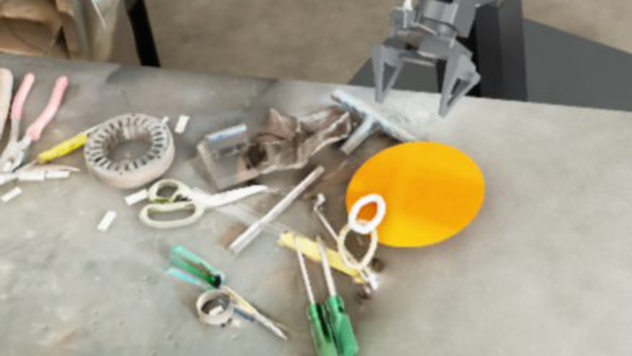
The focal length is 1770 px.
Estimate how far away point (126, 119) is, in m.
2.677
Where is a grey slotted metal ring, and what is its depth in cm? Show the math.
Position in the image: (101, 145)
Endpoints: (86, 161), (171, 140)
Size in pixels = sqrt((171 - 86)^2 + (161 - 140)^2) = 88 px
Physical size: about 12.9 cm
Depth = focal length * physical size / size in pixels = 1770 * 12.9 / 88 = 259.5 cm
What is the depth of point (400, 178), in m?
2.544
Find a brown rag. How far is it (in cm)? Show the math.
Position in the image: (281, 144)
Endpoints: (250, 141), (339, 139)
Size in pixels = sqrt((339 - 250)^2 + (141 - 139)^2) = 89 px
Physical size: about 13.3 cm
Depth = focal length * physical size / size in pixels = 1770 * 13.3 / 89 = 264.5 cm
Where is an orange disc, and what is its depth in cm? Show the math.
Position in the image: (453, 184)
Endpoints: (346, 194), (484, 194)
Size in pixels = 484 - 346 = 138 px
Physical size: about 19.7 cm
Depth = focal length * physical size / size in pixels = 1770 * 19.7 / 138 = 252.7 cm
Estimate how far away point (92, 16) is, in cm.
355.9
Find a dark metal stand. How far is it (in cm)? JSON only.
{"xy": [219, 161], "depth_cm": 260.7}
